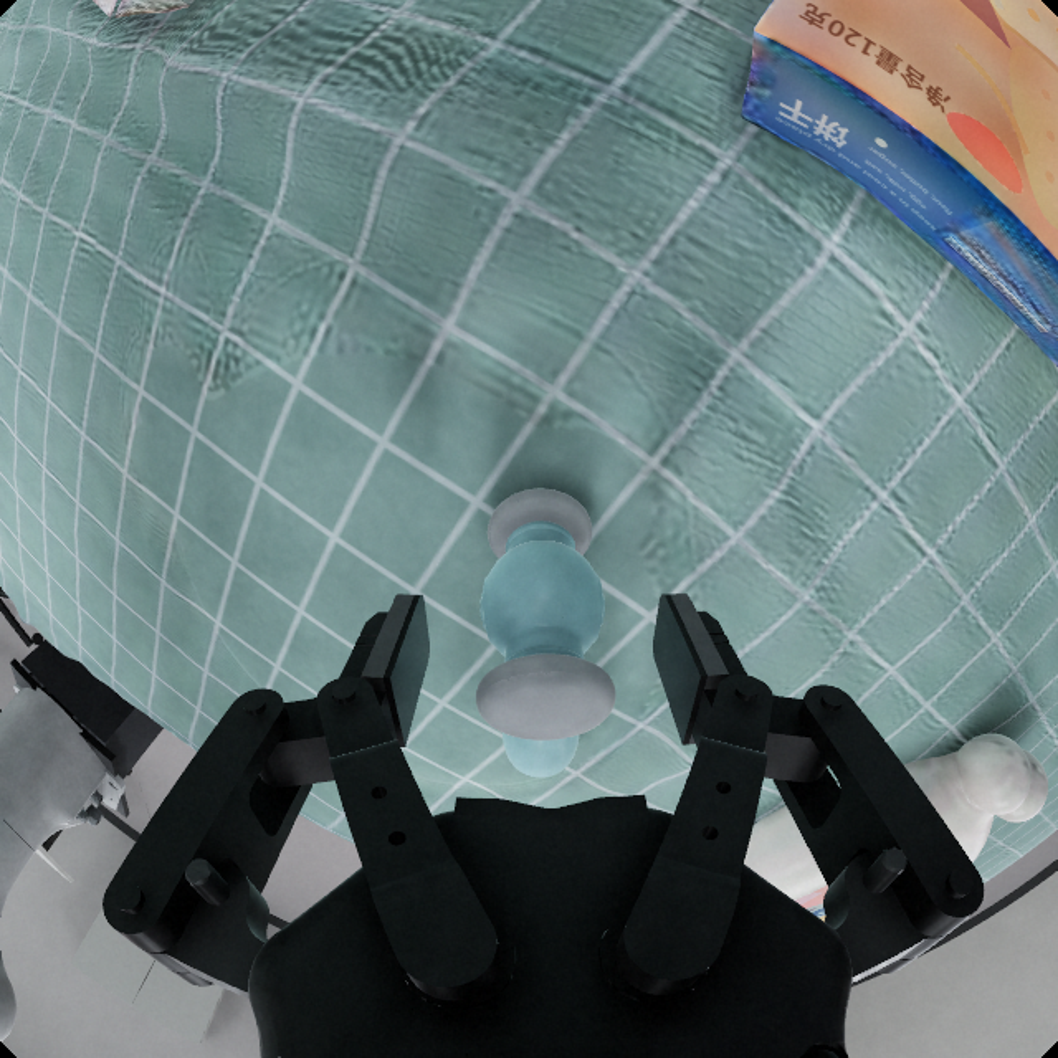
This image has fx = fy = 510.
| true width of the blue toy hammer | 1.2 in |
